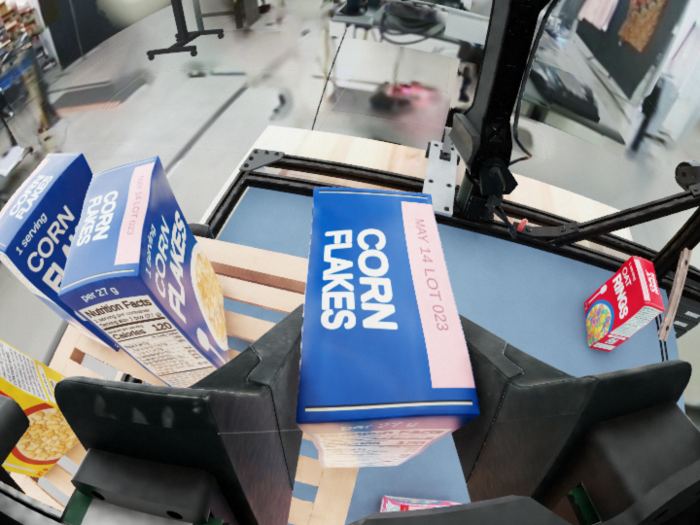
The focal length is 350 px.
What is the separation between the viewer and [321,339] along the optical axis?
7.6 centimetres

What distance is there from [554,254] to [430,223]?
49.6 cm

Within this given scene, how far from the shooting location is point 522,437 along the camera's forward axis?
0.054 meters

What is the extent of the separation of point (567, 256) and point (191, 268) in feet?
1.746

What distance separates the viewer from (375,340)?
7.5cm

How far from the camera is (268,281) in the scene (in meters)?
0.265

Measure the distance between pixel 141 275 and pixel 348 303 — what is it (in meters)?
0.079

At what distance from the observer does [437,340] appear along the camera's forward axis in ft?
0.249

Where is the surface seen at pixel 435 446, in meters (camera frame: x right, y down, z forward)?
(0.092, 0.198, 0.332)

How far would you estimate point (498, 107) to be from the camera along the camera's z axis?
353 millimetres

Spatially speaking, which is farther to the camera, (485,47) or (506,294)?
(506,294)

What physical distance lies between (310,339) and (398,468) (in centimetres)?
31.9

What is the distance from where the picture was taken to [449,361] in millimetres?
73

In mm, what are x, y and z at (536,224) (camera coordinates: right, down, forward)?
(311, -67, 525)

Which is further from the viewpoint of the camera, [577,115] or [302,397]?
[577,115]

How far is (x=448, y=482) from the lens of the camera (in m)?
0.308

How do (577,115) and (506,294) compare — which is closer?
(506,294)

